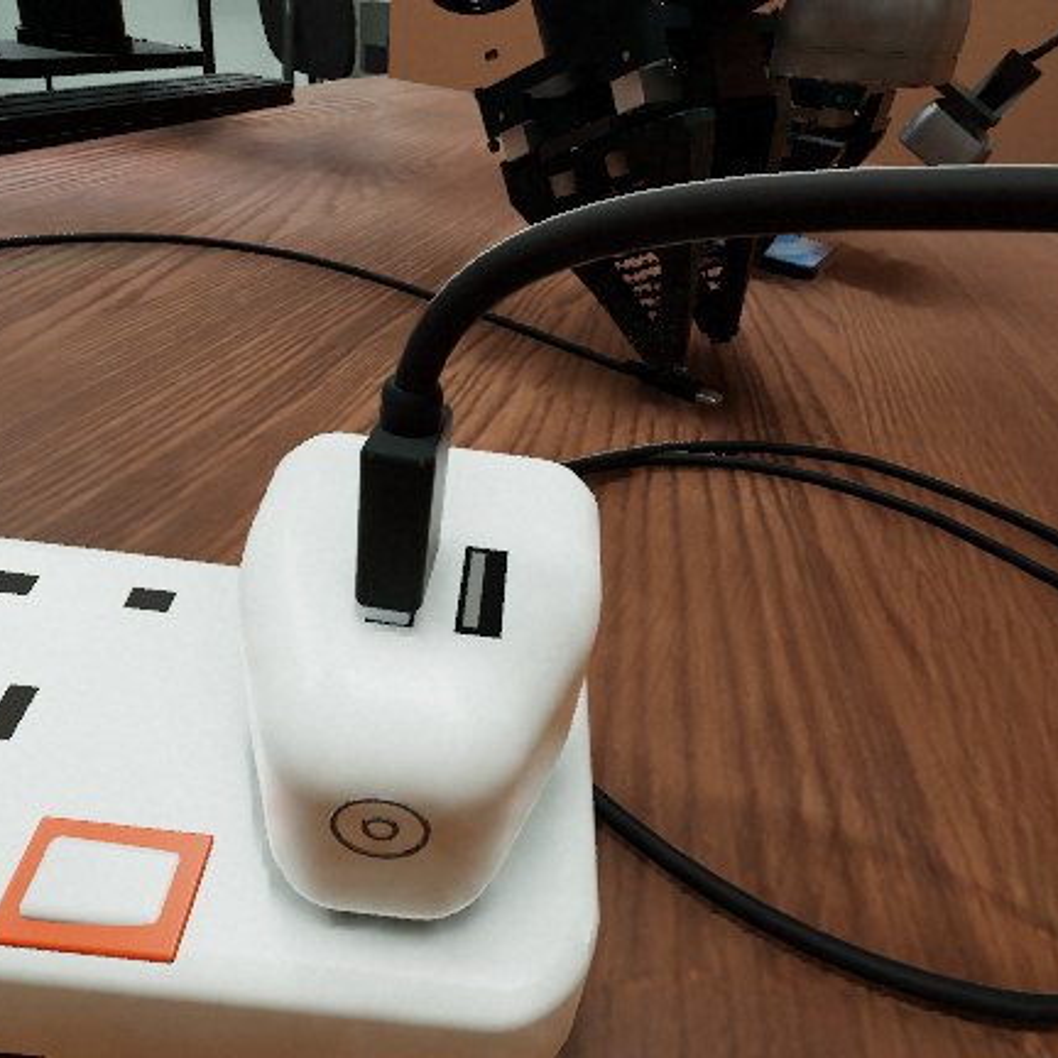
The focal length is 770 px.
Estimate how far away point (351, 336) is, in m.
0.299
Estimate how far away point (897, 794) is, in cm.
14.9
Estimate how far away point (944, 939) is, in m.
0.126
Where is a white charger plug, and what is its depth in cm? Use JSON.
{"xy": [385, 762], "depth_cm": 7.4}
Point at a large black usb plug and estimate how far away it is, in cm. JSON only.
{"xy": [410, 454], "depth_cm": 7.1}
